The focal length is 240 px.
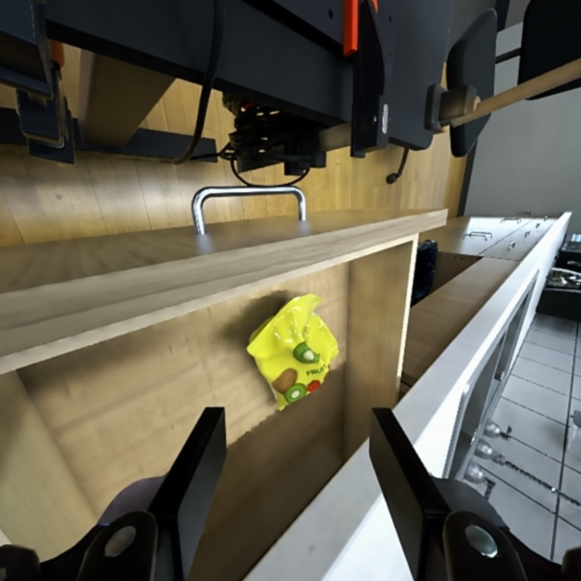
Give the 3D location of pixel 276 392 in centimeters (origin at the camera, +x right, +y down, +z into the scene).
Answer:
(-1.5, 11.6, 27.8)

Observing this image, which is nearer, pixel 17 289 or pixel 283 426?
pixel 17 289

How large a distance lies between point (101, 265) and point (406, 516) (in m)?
0.13

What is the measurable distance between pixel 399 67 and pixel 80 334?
35.0 cm

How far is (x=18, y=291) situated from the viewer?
0.238 feet

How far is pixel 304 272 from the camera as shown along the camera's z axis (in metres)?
0.17

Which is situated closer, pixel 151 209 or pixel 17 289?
pixel 17 289

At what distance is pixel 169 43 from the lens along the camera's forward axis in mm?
120

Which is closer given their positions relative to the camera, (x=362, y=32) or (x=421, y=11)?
(x=362, y=32)

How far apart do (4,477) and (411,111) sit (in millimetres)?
430

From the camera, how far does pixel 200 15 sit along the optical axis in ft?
0.41

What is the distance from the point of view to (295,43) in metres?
0.16

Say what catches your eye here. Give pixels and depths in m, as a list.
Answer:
- yellow snack bag [293,342]: 0.234 m

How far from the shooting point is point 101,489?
206mm

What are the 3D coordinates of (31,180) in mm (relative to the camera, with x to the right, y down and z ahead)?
(-642, -273, 598)

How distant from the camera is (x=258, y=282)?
14.7 centimetres

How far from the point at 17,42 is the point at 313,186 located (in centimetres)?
122.7

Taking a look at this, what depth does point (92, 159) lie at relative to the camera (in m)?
0.66
